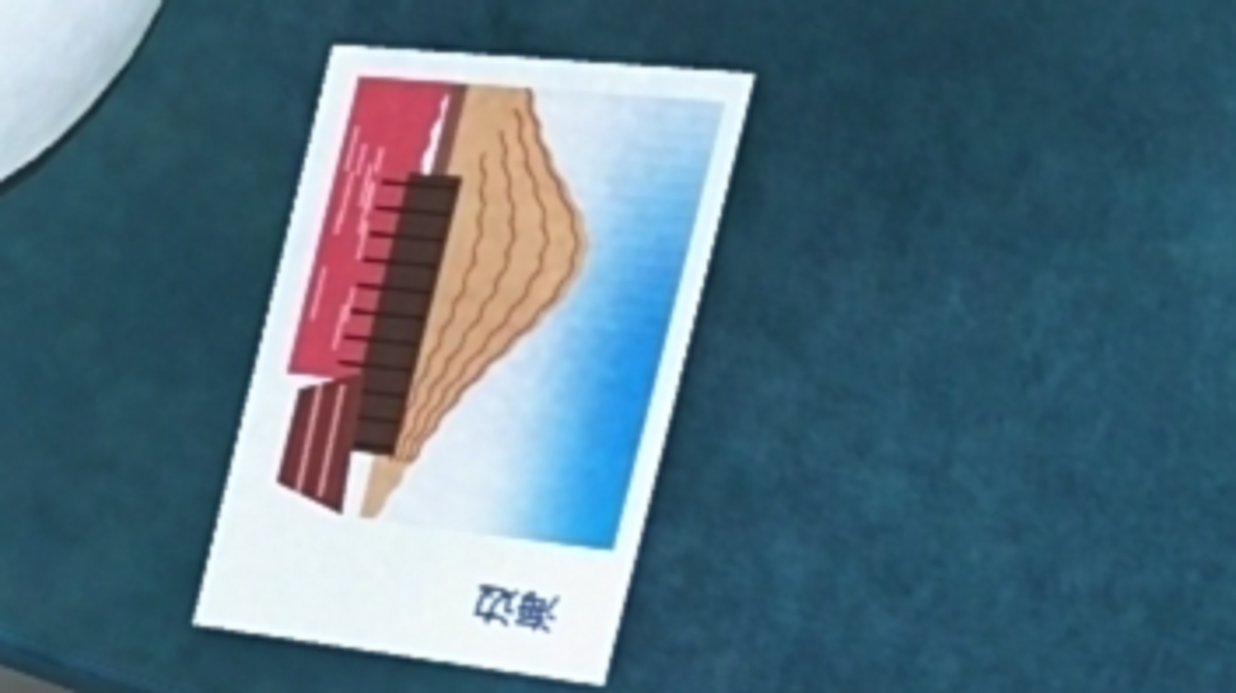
The longest side of the picture card is approximately 14 centimeters.
The breadth of the picture card is about 9 centimeters.
